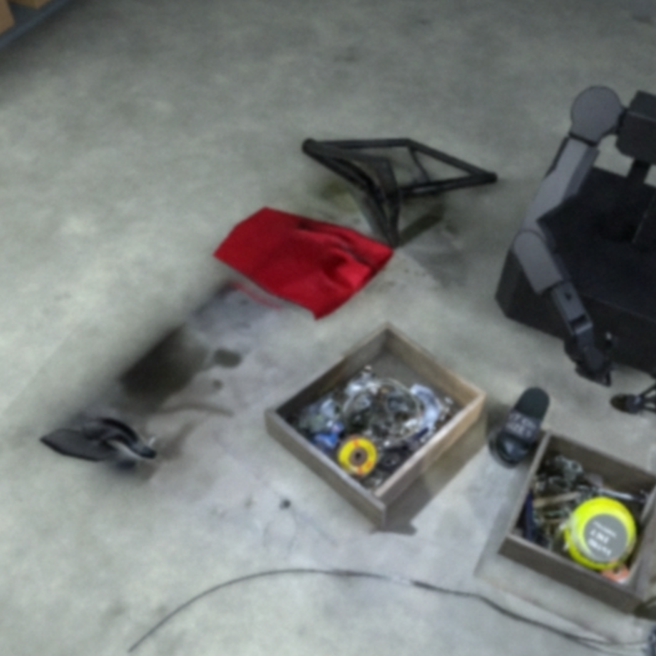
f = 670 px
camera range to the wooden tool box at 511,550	5.2 ft
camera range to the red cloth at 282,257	7.3 ft
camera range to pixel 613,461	5.5 ft
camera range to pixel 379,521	5.4 ft
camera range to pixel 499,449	5.9 ft
